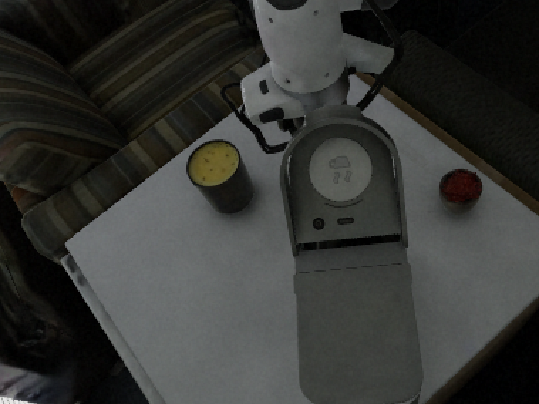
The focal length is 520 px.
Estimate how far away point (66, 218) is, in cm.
101.3
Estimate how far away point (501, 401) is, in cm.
130.1
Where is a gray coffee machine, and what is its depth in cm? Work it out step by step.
Pixel: (353, 326)
Edges: (296, 274), (409, 263)
Span in pixels = √((409 − 296)² + (274 − 263)²) = 114 px
Physical span ≈ 10.8 cm
Distance = focal length × physical span / span in pixels = 520 × 10.8 / 114 = 49.3 cm
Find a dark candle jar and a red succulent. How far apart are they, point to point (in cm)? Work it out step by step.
Dark candle jar: pixel (214, 179), depth ≈ 81.8 cm
Red succulent: pixel (457, 185), depth ≈ 76.5 cm
Difference across the image ≈ 36.3 cm
Depth difference = 81.8 − 76.5 = 5.3 cm
Total distance = √(difference across the image² + depth difference²) = √(36.3² + 5.3²) = 36.7 cm
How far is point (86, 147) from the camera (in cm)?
108.6
